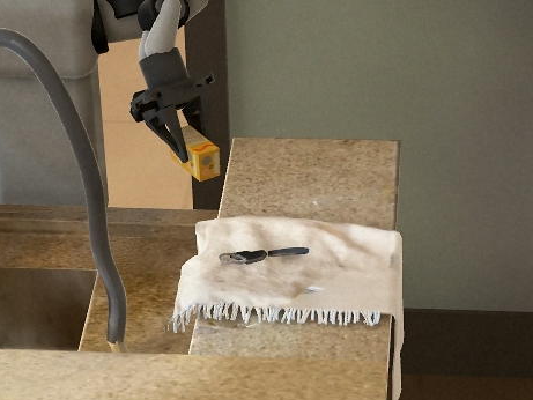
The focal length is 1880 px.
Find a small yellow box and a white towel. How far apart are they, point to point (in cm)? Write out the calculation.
Small yellow box: pixel (207, 157), depth: about 245.6 cm
White towel: pixel (333, 259), depth: about 234.0 cm
Offset in the image plane: about 20.8 cm
Depth offset = 245.6 - 234.0 = 11.6 cm
Distance = sqrt(offset in the image plane^2 + depth offset^2) = sqrt(20.8^2 + 11.6^2) = 23.8 cm
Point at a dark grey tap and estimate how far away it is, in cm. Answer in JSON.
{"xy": [46, 73], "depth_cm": 211.2}
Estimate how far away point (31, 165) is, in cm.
286.4
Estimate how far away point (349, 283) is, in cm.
229.4
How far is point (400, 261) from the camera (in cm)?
235.1
